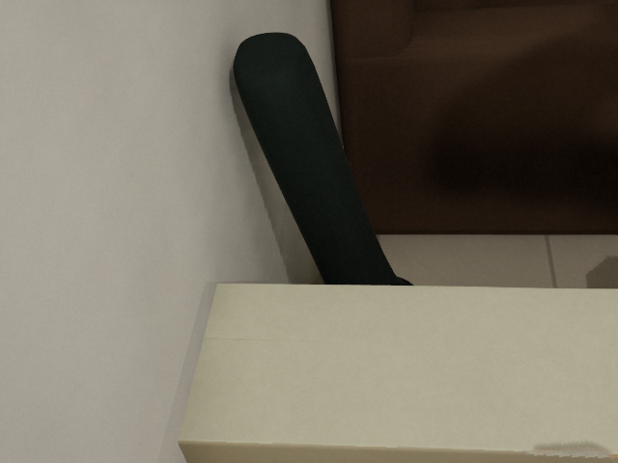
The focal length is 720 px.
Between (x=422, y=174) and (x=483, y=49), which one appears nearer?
(x=483, y=49)

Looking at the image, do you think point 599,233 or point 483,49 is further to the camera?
point 599,233

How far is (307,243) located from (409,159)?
96.4cm

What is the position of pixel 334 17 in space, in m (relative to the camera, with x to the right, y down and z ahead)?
(0.056, -0.467, 1.581)

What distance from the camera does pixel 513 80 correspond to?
1620 mm

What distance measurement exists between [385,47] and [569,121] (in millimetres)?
467

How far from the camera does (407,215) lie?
76.93 inches

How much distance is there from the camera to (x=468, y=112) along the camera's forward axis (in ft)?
5.56

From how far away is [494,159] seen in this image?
1.79 m

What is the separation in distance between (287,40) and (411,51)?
0.89 m

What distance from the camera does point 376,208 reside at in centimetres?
194.8

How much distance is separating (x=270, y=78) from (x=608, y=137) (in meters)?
1.23

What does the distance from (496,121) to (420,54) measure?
0.26 metres

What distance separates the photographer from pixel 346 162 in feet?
2.85

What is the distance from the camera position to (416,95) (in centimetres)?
167.5

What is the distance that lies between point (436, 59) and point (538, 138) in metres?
0.33

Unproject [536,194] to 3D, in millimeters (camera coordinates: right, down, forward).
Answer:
(581, -95, 1852)

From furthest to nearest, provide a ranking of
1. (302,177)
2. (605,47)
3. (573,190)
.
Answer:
1. (573,190)
2. (605,47)
3. (302,177)

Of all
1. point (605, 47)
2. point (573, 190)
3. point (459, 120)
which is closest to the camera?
point (605, 47)

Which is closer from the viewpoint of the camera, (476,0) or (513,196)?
(476,0)

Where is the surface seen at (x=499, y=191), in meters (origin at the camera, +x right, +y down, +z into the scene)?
(0.489, -0.103, 1.858)

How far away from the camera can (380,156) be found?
1.82 metres

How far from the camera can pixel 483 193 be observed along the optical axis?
1.87 meters
